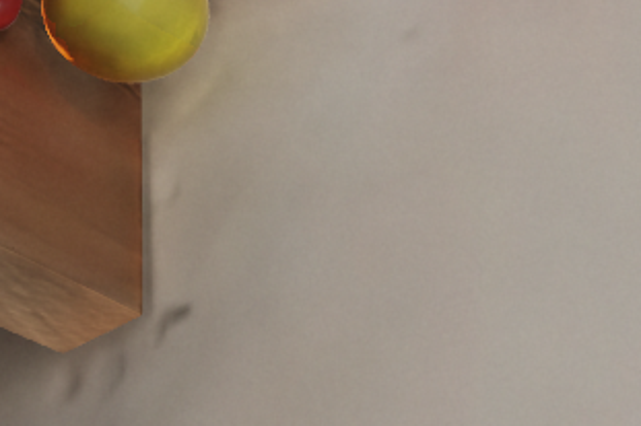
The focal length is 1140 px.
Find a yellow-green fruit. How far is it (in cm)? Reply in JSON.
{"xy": [122, 11], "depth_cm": 41.4}
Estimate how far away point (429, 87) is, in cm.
38.4
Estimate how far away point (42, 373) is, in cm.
45.6
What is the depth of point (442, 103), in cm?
37.8
